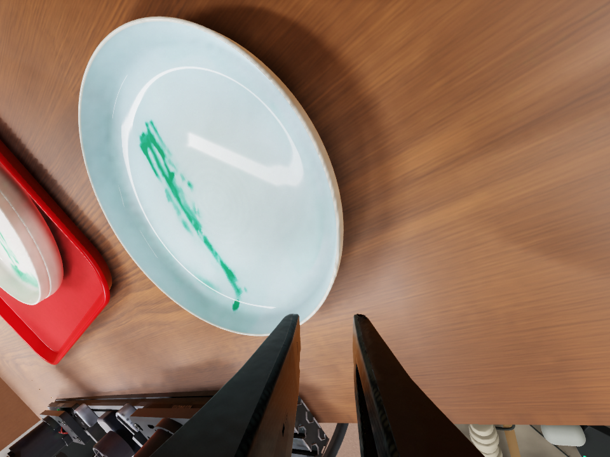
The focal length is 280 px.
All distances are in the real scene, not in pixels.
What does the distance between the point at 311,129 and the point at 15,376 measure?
1.135 meters

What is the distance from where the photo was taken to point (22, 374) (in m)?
0.779

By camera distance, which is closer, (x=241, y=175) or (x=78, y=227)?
(x=241, y=175)

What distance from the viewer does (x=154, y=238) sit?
0.233 meters

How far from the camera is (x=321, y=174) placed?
13.9cm

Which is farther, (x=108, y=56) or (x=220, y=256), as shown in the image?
(x=220, y=256)

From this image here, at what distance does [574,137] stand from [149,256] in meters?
0.264

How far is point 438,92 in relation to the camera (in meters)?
0.108

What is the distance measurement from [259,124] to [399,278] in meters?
0.110

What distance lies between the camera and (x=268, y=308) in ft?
0.662

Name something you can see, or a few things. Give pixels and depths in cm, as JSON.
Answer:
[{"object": "plate", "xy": [262, 185], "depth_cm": 16.3}]

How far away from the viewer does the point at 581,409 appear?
0.131m

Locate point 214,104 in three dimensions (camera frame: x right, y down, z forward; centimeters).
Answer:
(-4.7, -6.6, 15.6)

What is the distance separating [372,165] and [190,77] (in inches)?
4.19

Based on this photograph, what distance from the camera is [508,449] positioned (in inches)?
42.38

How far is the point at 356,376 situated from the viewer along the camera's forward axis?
0.276 feet

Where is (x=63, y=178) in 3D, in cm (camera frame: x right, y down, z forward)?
(-21.1, -4.5, 27.4)

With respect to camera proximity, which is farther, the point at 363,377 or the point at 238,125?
the point at 238,125
